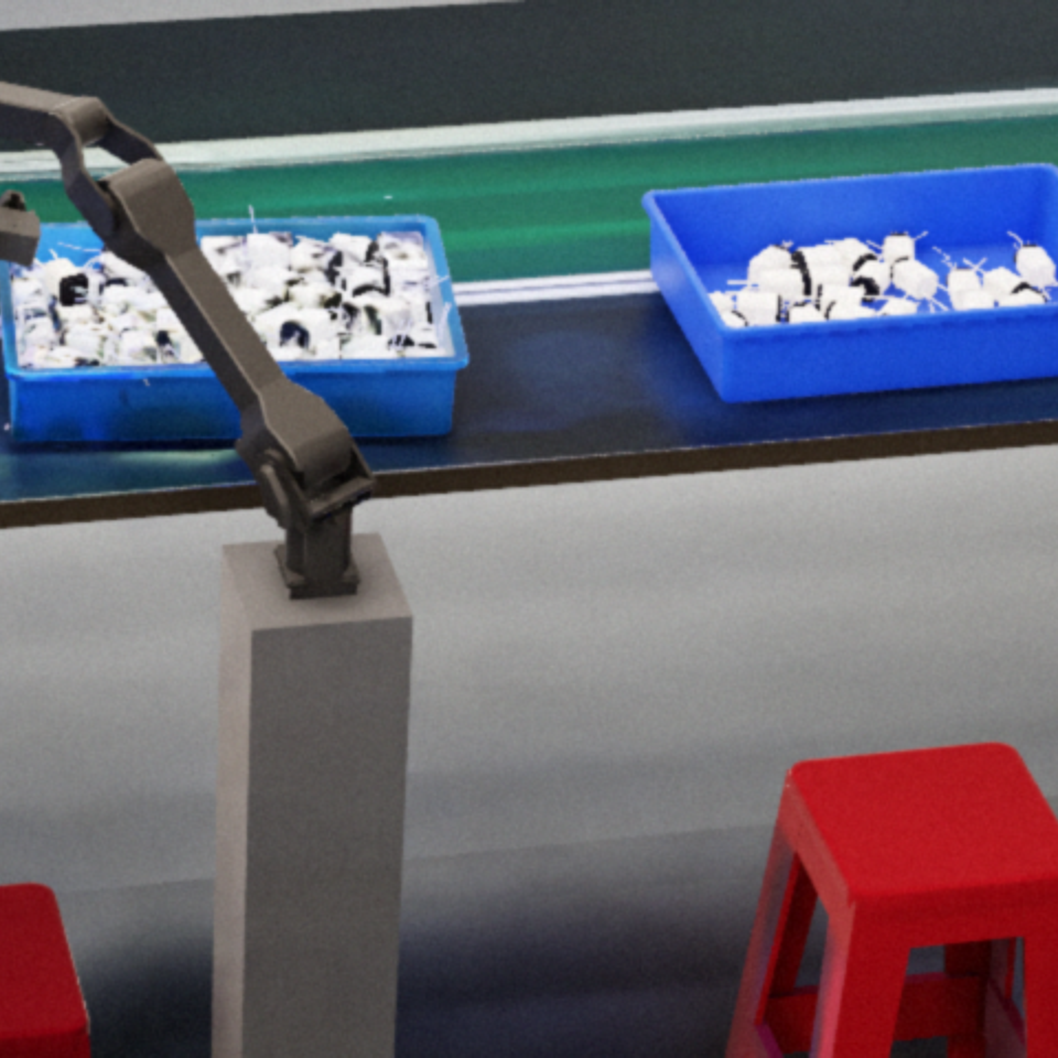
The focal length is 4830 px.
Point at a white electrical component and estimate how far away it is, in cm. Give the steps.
Position in the image: (296, 333)
Edge pixels: (282, 344), (329, 313)
Size in the image = √((329 - 282)² + (344 - 313)²) = 56 px
Actual size ≈ 5.2 cm
Depth = focal length · actual size / size in the image = 4830 · 5.2 / 56 = 448.5 cm
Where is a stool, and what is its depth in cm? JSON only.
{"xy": [880, 825], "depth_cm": 440.1}
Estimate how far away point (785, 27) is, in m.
5.164
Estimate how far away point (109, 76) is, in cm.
498.1
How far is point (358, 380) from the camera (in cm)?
434.0
